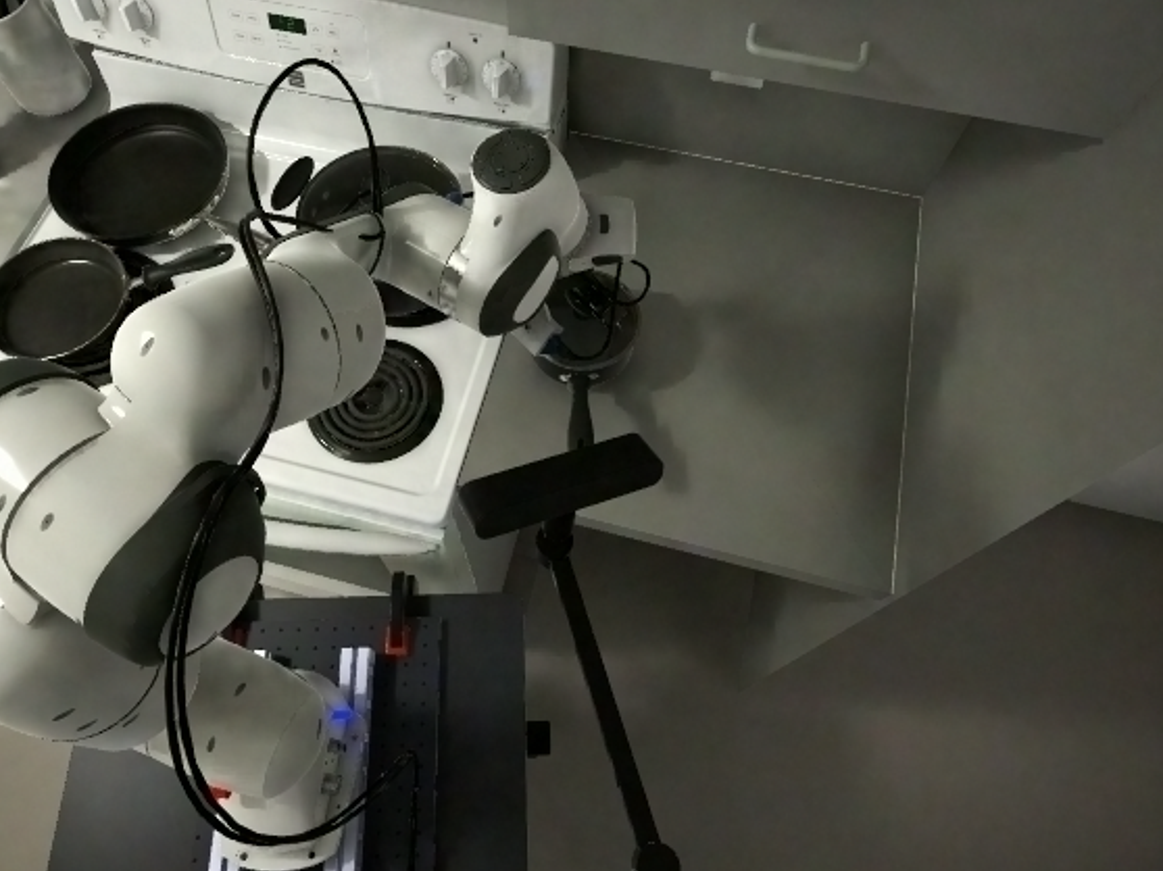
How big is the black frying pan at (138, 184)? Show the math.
Physical size ≈ 27.6 cm
Opposite edges: (47, 180), (228, 169)
Size in the image = √((228 - 47)² + (180 - 169)²) = 181 px
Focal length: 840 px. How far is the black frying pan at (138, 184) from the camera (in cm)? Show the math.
Distance = focal length × physical size / size in the image = 840 × 27.6 / 181 = 128.1 cm
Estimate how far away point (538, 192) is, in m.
0.71
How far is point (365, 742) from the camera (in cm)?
107.0
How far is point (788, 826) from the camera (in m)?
1.72
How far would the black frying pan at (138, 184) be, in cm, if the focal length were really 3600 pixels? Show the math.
Distance = focal length × physical size / size in the image = 3600 × 27.6 / 181 = 549.0 cm
